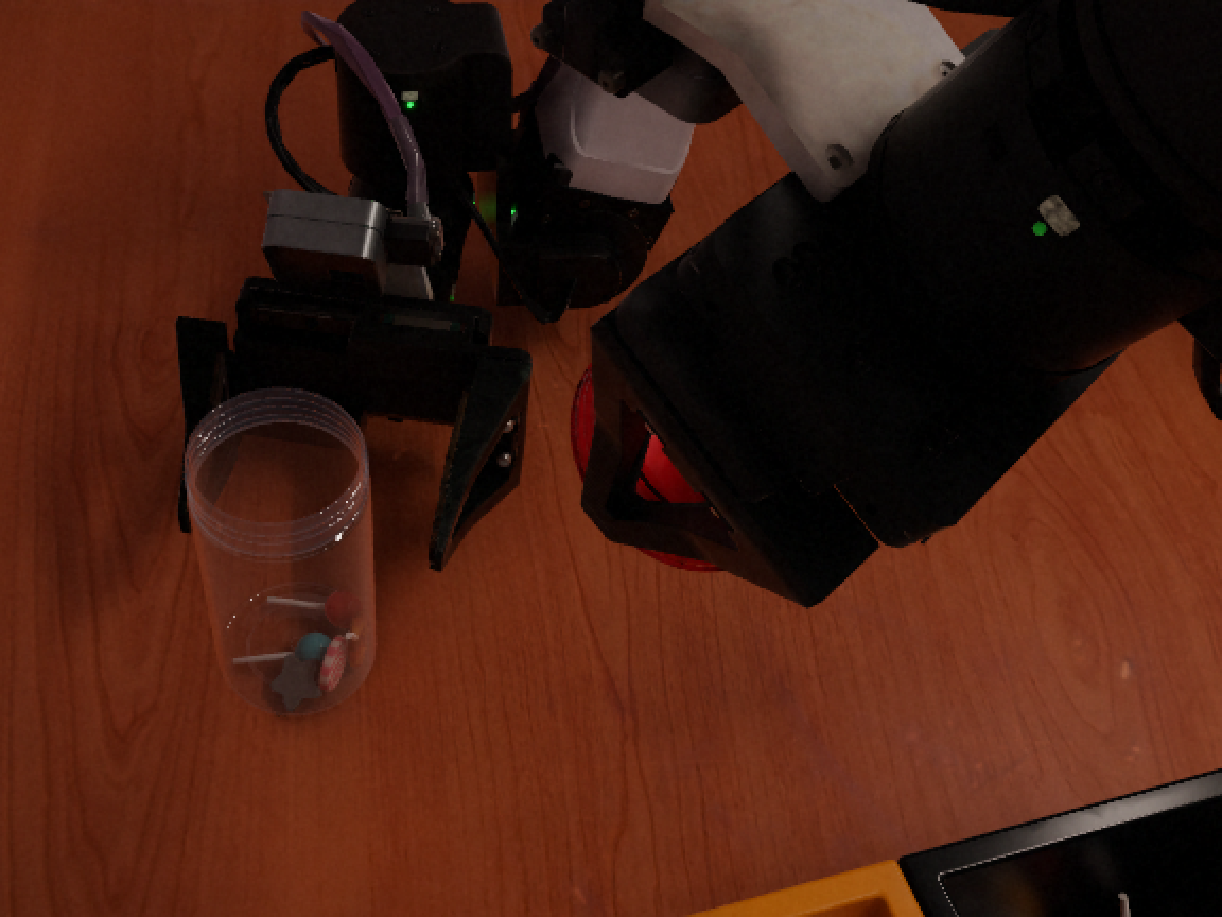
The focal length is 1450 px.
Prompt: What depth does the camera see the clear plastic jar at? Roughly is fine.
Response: Roughly 49 centimetres.

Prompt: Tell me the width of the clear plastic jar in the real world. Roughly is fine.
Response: Roughly 6 centimetres.

